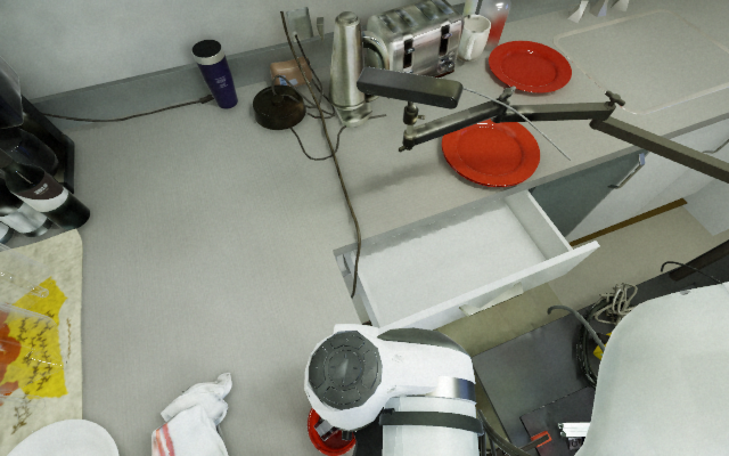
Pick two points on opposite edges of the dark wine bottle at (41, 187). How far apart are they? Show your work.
Physical span ~ 7.6 cm
Opposite edges: (29, 205), (50, 175)
Span in pixels = sqrt((50 - 29)**2 + (205 - 175)**2) = 37 px
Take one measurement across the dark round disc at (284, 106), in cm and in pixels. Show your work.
Physical span ~ 14.5 cm
Opposite edges: (254, 113), (304, 102)
Span in pixels = sqrt((304 - 254)**2 + (113 - 102)**2) = 51 px
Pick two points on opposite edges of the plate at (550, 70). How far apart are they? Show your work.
Physical span ~ 26.2 cm
Opposite edges: (489, 66), (570, 66)
Span in pixels = 570 - 489 = 81 px
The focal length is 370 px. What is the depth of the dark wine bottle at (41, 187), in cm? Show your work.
Depth = focal length * physical span / span in pixels = 370 * 7.6 / 37 = 76.0 cm
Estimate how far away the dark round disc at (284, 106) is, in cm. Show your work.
Depth = focal length * physical span / span in pixels = 370 * 14.5 / 51 = 105.2 cm
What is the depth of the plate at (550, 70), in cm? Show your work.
Depth = focal length * physical span / span in pixels = 370 * 26.2 / 81 = 119.7 cm
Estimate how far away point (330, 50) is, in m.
1.16
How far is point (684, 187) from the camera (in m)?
1.75
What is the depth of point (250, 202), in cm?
92.9
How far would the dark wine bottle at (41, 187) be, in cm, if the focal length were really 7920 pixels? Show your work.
Depth = focal length * physical span / span in pixels = 7920 * 7.6 / 37 = 1626.8 cm
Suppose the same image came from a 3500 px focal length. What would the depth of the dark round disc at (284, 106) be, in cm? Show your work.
Depth = focal length * physical span / span in pixels = 3500 * 14.5 / 51 = 995.1 cm
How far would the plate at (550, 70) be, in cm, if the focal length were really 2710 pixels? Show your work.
Depth = focal length * physical span / span in pixels = 2710 * 26.2 / 81 = 876.6 cm
